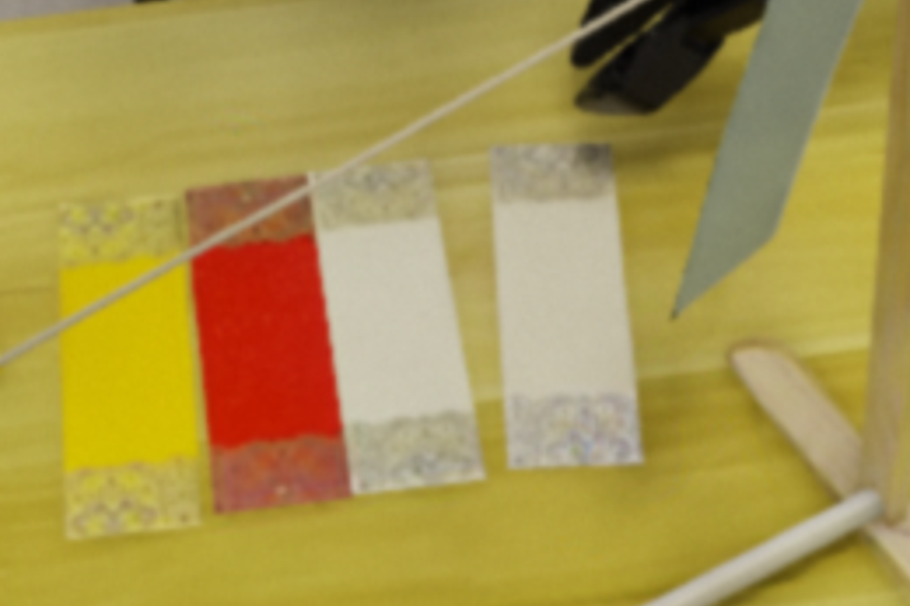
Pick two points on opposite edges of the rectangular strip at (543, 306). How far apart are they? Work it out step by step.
Real size ≈ 6.9 cm
Edge pixels: (497, 311), (625, 299)
Size in pixels = √((625 − 497)² + (311 − 299)²) = 129 px
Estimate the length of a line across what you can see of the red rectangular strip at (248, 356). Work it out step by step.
Real size ≈ 7.1 cm
Edge pixels: (200, 364), (331, 345)
Size in pixels = √((331 − 200)² + (364 − 345)²) = 132 px
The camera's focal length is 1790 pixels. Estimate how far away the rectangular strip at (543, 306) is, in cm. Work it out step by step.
Distance from the camera = focal length × real size / size in pixels = 1790 × 6.9 / 129 = 95.7 cm
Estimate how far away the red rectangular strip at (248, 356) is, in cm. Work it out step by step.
Distance from the camera = focal length × real size / size in pixels = 1790 × 7.1 / 132 = 96.3 cm
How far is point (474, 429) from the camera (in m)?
0.93
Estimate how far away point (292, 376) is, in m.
0.94
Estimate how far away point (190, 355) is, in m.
0.95
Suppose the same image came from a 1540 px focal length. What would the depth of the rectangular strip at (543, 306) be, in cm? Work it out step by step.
Distance from the camera = focal length × real size / size in pixels = 1540 × 6.9 / 129 = 82.4 cm
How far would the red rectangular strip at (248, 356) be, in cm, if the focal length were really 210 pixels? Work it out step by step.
Distance from the camera = focal length × real size / size in pixels = 210 × 7.1 / 132 = 11.3 cm
